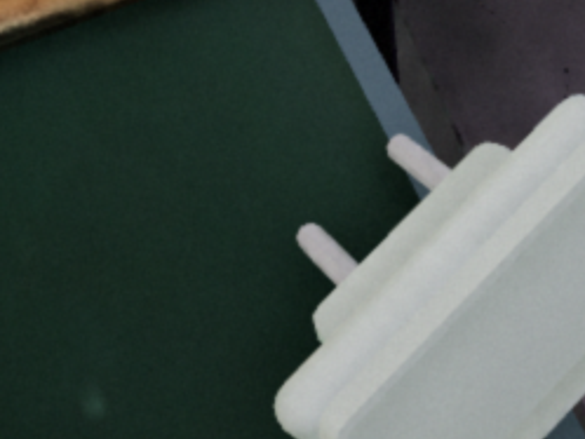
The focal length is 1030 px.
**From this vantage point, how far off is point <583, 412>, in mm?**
Its depth is about 612 mm.

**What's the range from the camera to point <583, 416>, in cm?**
About 61.5 cm.

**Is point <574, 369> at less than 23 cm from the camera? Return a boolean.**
true

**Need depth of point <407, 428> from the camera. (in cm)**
I'd say 11.7 cm.

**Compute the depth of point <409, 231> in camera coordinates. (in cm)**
The depth is 12.7 cm.

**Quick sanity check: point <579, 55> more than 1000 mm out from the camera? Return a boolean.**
false

